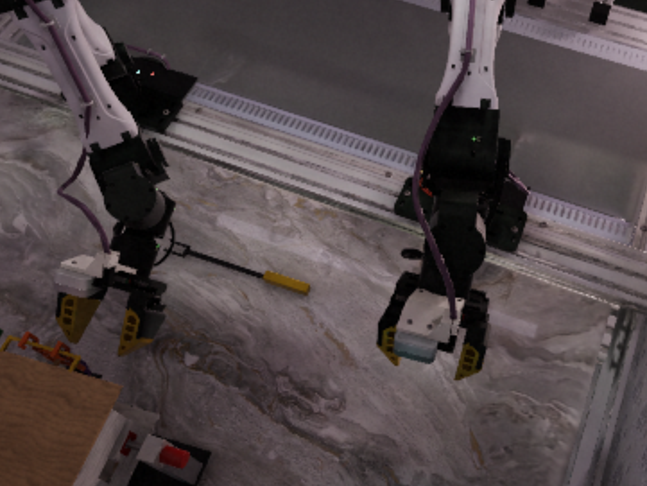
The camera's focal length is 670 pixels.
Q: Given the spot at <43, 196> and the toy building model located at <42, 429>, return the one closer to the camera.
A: toy building model located at <42, 429>
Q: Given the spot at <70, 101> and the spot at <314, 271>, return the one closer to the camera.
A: spot at <70, 101>
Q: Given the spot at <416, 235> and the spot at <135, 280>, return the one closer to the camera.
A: spot at <135, 280>
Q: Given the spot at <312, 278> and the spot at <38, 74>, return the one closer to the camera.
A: spot at <312, 278>
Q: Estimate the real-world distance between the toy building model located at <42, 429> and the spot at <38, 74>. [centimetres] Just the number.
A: 75.6
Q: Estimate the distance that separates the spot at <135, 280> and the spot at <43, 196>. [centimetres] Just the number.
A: 35.4
